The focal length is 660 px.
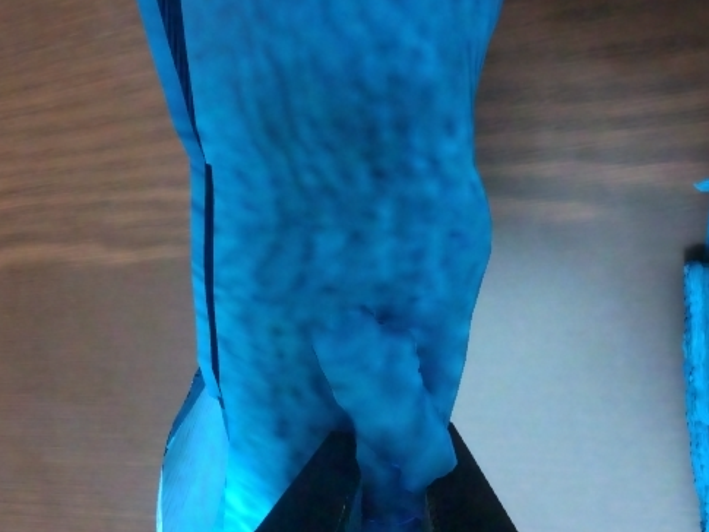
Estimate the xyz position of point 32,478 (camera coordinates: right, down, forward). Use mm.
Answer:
(-153, 102, 322)

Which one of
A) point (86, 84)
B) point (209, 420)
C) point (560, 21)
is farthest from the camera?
point (86, 84)

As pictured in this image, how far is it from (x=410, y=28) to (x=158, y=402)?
0.255 m

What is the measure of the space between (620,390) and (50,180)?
0.785 ft

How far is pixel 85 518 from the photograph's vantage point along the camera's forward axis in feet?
1.032

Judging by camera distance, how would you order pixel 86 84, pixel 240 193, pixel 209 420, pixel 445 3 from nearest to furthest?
pixel 445 3 → pixel 240 193 → pixel 209 420 → pixel 86 84

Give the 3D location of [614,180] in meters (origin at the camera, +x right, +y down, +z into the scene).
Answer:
(0.081, -0.027, 0.201)

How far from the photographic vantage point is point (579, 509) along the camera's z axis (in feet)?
0.741

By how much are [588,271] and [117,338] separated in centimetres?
19.5

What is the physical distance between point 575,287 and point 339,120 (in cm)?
16.5

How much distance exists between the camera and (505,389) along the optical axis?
0.227 m

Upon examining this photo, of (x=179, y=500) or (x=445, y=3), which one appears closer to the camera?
(x=445, y=3)

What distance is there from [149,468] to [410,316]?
0.817 ft

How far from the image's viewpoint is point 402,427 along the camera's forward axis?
0.073 metres

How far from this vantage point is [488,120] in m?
0.212

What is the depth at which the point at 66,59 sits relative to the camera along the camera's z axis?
0.268m

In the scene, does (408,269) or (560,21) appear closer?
(408,269)

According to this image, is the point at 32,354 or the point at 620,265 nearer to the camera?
the point at 620,265

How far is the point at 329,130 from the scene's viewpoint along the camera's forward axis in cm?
6.7

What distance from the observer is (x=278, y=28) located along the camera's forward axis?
65 mm

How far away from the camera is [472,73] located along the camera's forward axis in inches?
2.64

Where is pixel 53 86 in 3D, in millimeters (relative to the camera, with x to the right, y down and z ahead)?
(-121, -72, 273)

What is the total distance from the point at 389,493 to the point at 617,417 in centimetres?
16.4
